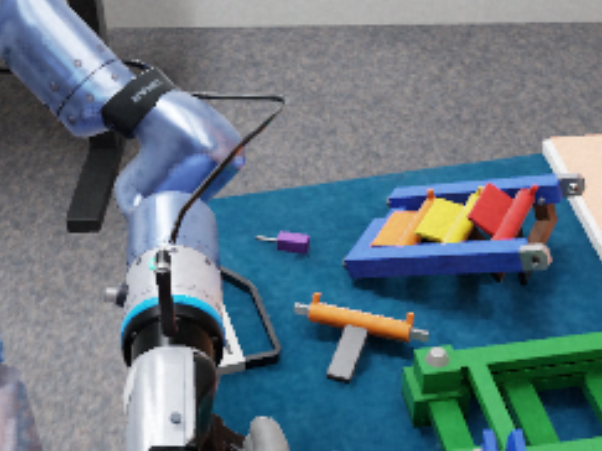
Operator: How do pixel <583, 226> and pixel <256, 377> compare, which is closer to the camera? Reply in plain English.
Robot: Going with pixel <256, 377>.
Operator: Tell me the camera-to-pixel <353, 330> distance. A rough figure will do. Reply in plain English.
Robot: Roughly 96 centimetres from the viewpoint.
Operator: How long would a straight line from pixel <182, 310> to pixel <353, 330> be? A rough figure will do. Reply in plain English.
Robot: Somewhere around 36 centimetres.
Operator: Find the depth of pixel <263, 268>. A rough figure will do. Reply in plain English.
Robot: Somewhere near 107 centimetres.
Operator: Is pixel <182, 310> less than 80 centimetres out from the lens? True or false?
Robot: True
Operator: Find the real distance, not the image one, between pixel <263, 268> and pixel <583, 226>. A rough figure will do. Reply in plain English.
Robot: I'd say 32 centimetres.
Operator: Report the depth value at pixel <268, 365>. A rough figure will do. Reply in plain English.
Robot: Close to 95 centimetres.
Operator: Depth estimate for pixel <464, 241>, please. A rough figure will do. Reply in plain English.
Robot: I'd say 102 centimetres.
